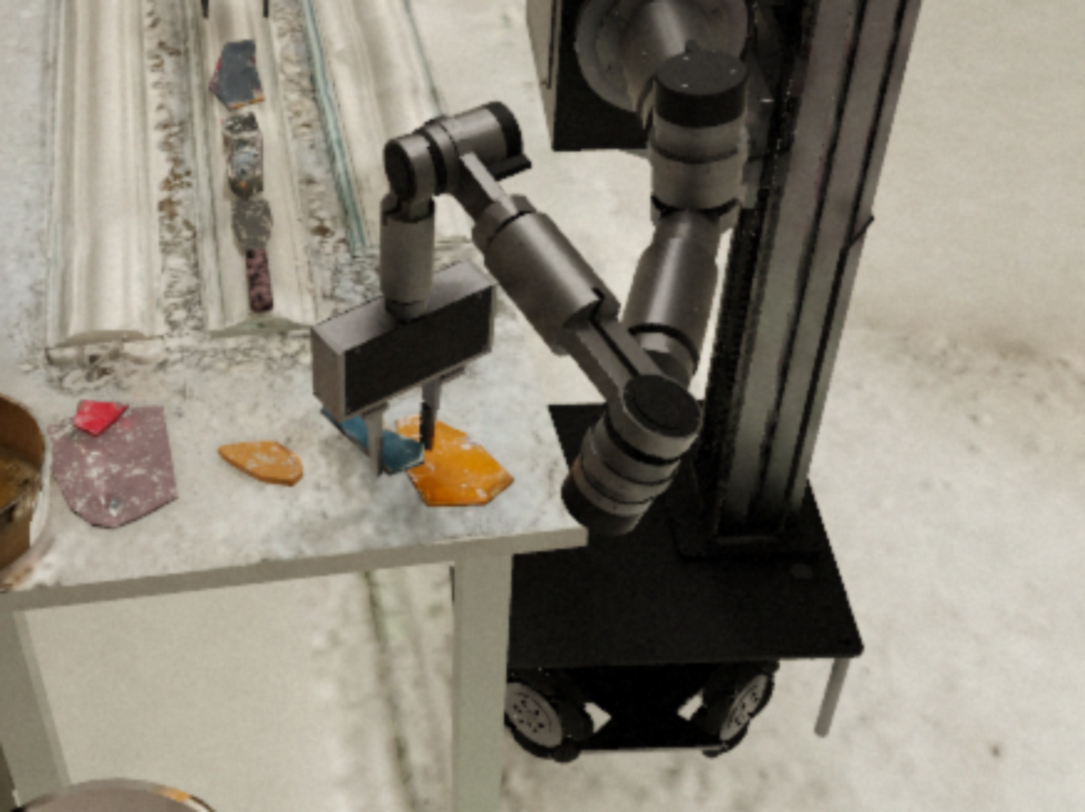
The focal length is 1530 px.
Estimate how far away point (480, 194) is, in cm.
114.3
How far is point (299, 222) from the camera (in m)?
1.73
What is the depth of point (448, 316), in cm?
127.3
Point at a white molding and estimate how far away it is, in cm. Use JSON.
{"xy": [105, 167], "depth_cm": 178.6}
